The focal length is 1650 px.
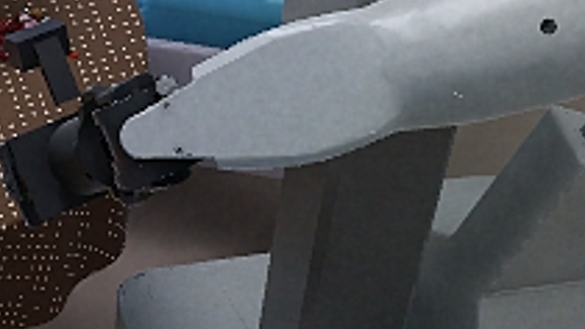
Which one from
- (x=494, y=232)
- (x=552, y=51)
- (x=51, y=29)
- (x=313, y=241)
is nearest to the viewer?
(x=552, y=51)

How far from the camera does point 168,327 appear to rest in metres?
1.99

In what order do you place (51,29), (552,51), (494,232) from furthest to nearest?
(494,232) → (51,29) → (552,51)

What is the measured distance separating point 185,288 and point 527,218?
0.49 m

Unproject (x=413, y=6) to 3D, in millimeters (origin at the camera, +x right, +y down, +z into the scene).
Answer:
(78, -102, 1075)

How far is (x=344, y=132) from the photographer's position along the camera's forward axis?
1.07 metres

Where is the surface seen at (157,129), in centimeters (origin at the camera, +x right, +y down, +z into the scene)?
(-8.7, -2.2, 106.8)

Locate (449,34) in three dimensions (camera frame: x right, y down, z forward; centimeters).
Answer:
(10.0, -8.2, 106.0)

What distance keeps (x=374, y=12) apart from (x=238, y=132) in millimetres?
119

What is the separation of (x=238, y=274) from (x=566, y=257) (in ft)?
1.51

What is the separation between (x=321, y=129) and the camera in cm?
106.8

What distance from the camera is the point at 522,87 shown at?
1071 mm

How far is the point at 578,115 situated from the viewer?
68.02 inches

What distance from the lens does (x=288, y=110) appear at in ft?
3.50

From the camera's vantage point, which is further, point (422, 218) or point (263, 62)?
point (422, 218)

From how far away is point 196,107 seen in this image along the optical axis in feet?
3.50

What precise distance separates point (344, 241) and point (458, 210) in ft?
1.13

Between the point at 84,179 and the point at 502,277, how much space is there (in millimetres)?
701

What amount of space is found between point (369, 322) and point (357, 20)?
2.293ft

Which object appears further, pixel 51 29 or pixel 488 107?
pixel 51 29

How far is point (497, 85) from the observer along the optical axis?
3.503ft

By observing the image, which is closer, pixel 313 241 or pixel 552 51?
pixel 552 51

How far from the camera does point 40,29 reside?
1.21 metres
